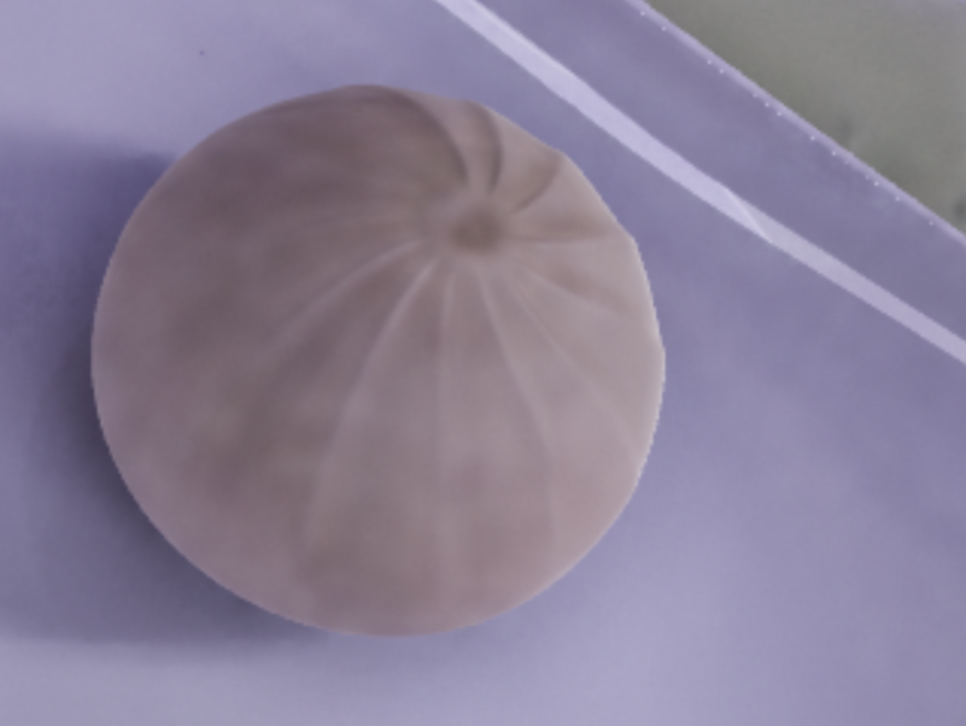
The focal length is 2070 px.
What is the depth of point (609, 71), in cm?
22.6
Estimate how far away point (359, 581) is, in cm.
17.4
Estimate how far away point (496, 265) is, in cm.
17.2
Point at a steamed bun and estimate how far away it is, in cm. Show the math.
Pixel: (487, 353)
Edge pixels: (179, 159), (580, 560)
Apparent size = sqrt((580 - 179)**2 + (560 - 159)**2) = 567 px
Physical size ~ 4.9 cm
Distance from the camera = focal length * physical size / apparent size = 2070 * 4.9 / 567 = 17.9 cm
